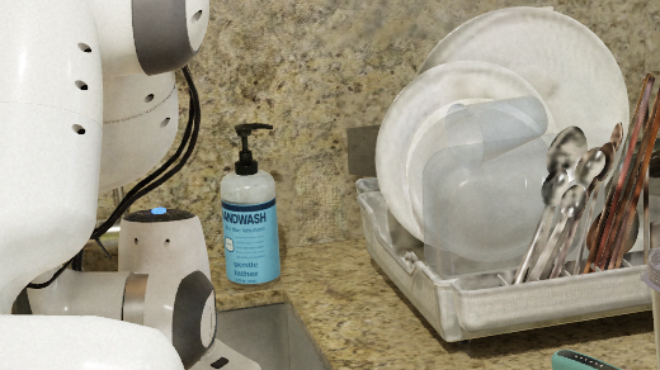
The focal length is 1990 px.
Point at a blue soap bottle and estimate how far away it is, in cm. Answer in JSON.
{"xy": [248, 203], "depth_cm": 224.7}
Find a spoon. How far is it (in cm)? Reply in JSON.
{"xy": [554, 181], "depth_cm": 203.0}
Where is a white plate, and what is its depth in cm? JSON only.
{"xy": [423, 129], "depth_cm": 221.8}
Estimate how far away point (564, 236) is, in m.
2.044
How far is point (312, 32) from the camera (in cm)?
232.3
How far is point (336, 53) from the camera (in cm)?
234.0
